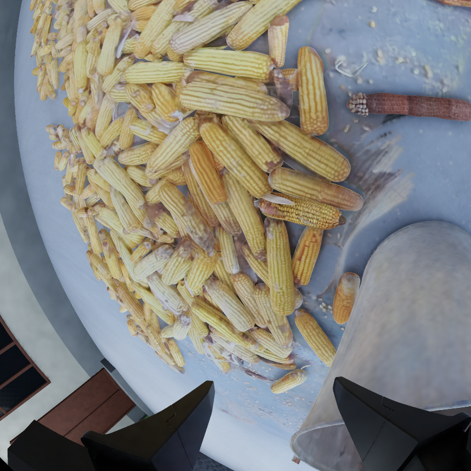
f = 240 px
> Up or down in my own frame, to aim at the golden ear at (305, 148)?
up
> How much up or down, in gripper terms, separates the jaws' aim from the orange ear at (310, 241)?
18 mm up
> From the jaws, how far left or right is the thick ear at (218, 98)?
77 mm to the left
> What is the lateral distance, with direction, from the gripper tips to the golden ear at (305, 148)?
69 mm to the right
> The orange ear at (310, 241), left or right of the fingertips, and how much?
91 mm to the right
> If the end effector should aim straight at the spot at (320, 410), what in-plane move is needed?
44 mm to the right and 76 mm down
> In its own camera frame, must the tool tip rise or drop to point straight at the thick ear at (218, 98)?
up
